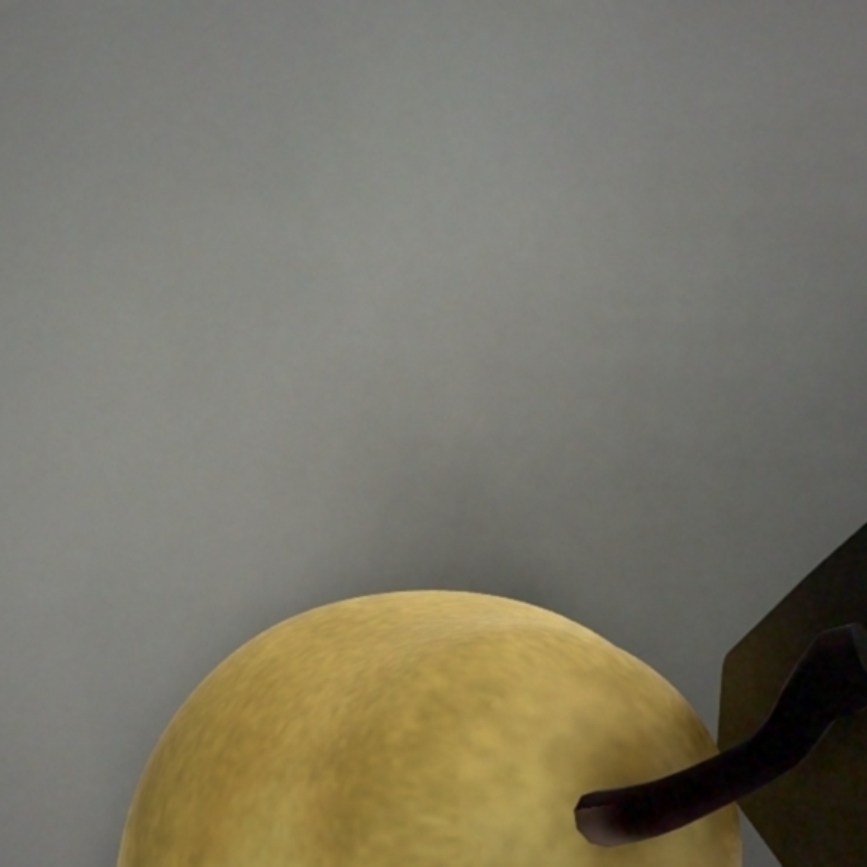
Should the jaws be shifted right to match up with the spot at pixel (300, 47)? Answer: No
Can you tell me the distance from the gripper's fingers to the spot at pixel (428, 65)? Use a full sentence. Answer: The spot at pixel (428, 65) sits 166 mm from the gripper's fingertips.
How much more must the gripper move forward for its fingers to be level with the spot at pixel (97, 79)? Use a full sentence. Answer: The gripper's remaining advance to be level with the spot at pixel (97, 79) is 138 mm.
